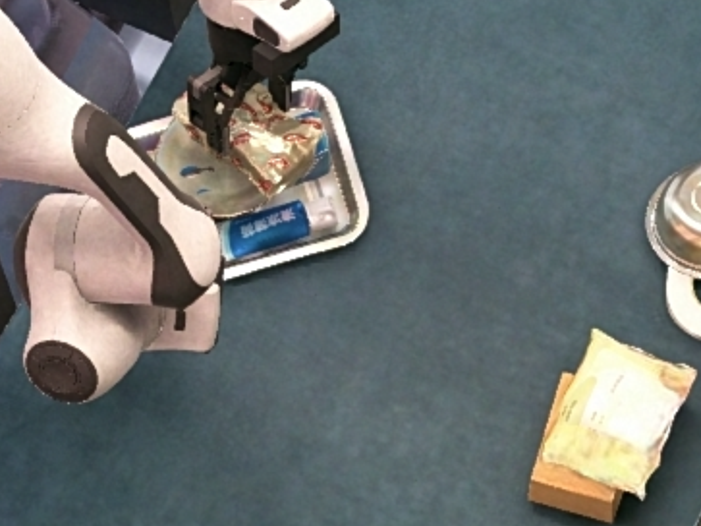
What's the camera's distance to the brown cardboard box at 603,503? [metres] 3.89
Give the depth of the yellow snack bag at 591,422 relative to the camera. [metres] 3.90
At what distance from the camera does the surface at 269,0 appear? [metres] 3.83
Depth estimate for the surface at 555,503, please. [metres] 3.94
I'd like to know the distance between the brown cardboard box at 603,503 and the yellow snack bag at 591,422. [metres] 0.08
